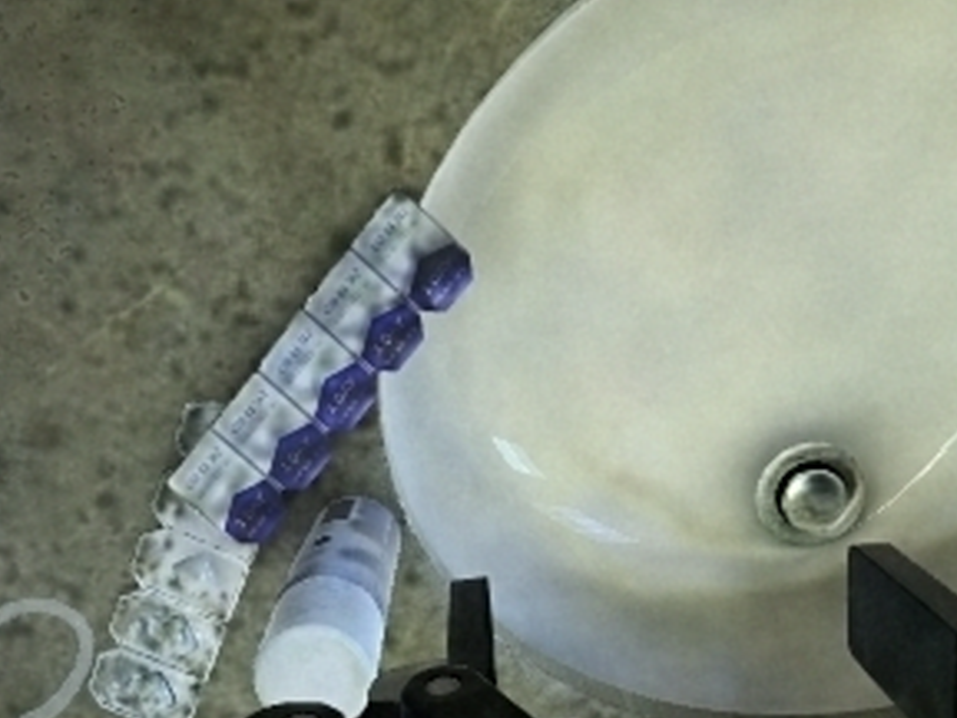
* **jaws-to-off-white c-shaped band at (87, 646) translation:** Left: 193 mm, down: 101 mm and forward: 186 mm
* **shift to point the fingers at the surface at (346, 90):** Left: 80 mm and up: 118 mm
* **the small bottle at (342, 537) left/right of gripper:** Left
* **the surface at (352, 567) L/R of the gripper:** Left
* **approach-axis distance from the fingertips to the small bottle at (342, 537):** 142 mm
